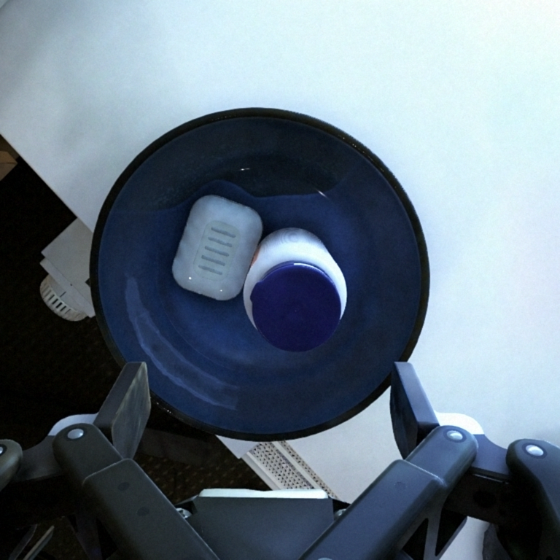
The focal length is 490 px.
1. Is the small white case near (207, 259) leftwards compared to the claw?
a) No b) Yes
b
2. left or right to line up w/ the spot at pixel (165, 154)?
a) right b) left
b
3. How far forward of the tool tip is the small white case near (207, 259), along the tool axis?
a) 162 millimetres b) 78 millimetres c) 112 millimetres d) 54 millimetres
c
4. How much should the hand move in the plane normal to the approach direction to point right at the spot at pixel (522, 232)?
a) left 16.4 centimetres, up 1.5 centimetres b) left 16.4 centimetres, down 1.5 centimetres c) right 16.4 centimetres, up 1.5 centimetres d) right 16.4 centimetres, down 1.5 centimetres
c
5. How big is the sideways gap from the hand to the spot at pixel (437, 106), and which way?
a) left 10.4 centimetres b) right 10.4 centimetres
b
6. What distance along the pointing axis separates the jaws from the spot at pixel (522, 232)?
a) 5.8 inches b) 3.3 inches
a
